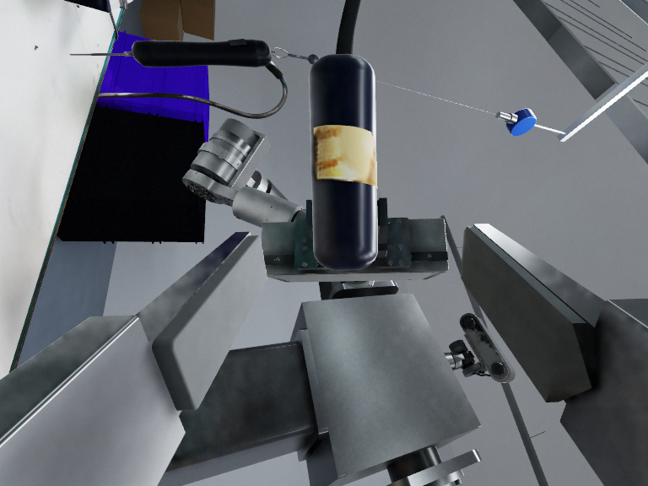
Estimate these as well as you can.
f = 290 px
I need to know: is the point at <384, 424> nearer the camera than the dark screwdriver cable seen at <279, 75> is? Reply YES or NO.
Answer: YES.
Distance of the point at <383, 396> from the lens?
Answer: It's 17.7in away.
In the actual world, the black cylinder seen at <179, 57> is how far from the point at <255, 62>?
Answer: It's about 4.4in.
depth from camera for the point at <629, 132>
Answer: Estimated at 26.7in.
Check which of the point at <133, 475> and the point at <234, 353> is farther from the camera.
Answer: The point at <234, 353> is more distant.
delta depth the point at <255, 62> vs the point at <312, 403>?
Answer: Close to 3.0in.
